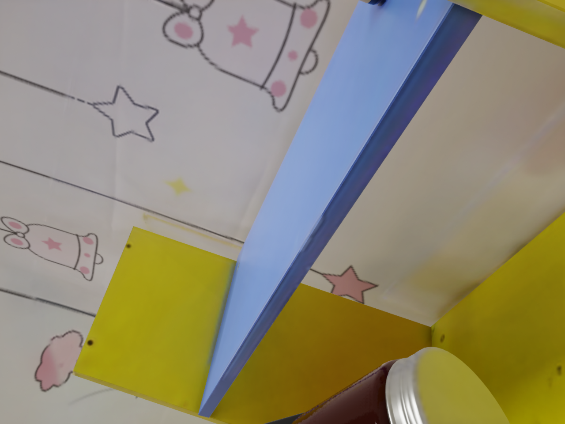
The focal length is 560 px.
**What's the range from the camera to the spot at pixel [522, 293]? (Unit: mm)**
The spot at pixel [522, 293] has a depth from the camera of 569 millimetres.

**How far away does the spot at pixel [190, 313] sit from the point where this was shot? (Unit: mm)**
Seen from the camera, the spot at pixel [190, 313] lies at a depth of 654 millimetres.

**I'm checking: the spot at pixel [411, 105] further than 300 millimetres from the camera?**
no

**If I'm looking through this camera, how far away is the spot at pixel [433, 60]? (Unit: mm)**
The photo places the spot at pixel [433, 60] at a depth of 232 millimetres.

**Estimate how far from the lens the spot at pixel [380, 353] is. (Unit: mm)**
From the lens, the spot at pixel [380, 353] is about 693 millimetres away.

**Can you tell if the spot at pixel [419, 55] is more than 300 millimetres away from the camera?**
no

**Give me the range from the camera to the spot at pixel [295, 217]. (Unit: mm)**
From the viewpoint of this photo, the spot at pixel [295, 217] is 399 millimetres away.

